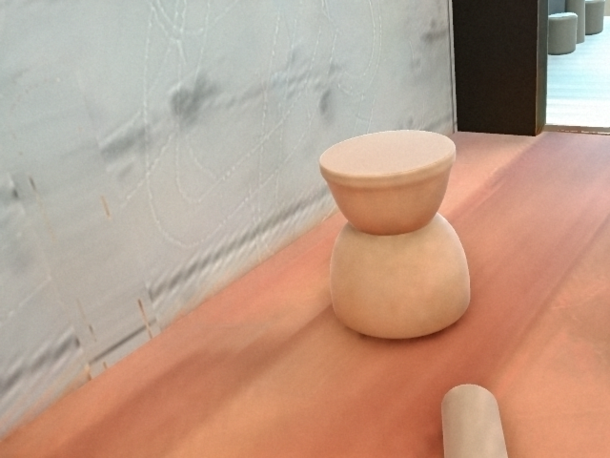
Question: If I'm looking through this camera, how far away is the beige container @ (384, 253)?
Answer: 17.2 cm

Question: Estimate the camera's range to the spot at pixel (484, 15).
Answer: 31.2 cm

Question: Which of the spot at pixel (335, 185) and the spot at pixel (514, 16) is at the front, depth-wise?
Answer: the spot at pixel (335, 185)

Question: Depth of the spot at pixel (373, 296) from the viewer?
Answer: 17.4 cm

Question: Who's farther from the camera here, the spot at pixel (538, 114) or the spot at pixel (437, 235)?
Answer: the spot at pixel (538, 114)

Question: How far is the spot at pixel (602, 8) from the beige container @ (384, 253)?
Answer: 46.7 cm

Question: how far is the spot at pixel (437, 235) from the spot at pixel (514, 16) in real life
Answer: 18.4 cm

